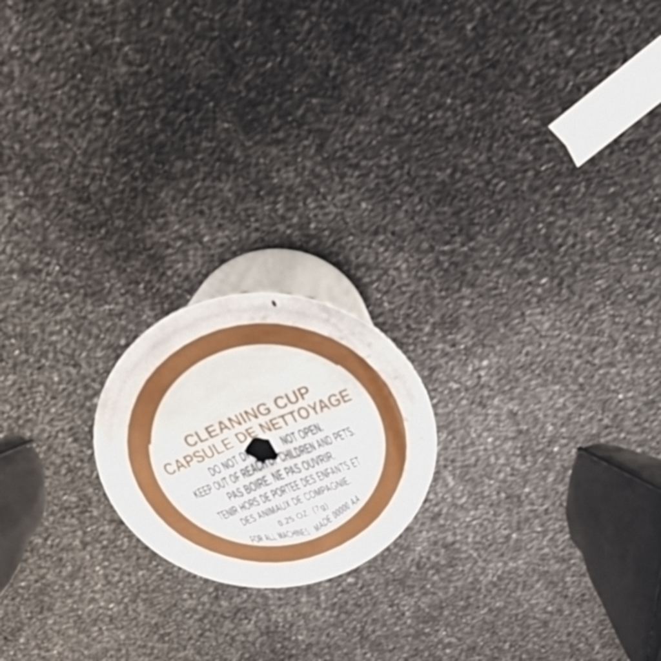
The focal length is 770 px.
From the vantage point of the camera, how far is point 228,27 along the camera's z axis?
5.24 inches

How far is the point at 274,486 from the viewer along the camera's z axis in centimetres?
11.8

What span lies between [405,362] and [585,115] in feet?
0.212

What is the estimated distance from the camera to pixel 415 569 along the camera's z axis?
180mm

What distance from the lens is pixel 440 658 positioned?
19.2 cm

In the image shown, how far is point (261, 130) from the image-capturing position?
0.460 ft

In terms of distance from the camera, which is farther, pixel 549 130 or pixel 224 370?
pixel 549 130

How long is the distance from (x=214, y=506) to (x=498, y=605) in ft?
0.319

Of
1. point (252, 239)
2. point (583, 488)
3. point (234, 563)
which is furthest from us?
point (252, 239)

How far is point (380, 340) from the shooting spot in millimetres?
108

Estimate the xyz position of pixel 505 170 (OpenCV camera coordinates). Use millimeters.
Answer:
(33, -30, 144)

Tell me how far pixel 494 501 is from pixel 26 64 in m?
0.130

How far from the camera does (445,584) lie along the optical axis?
182 millimetres

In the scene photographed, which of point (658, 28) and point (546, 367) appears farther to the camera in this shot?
point (546, 367)

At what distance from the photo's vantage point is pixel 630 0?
133mm

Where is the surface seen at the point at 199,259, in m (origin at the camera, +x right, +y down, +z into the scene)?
(-0.026, -0.014, 0.150)
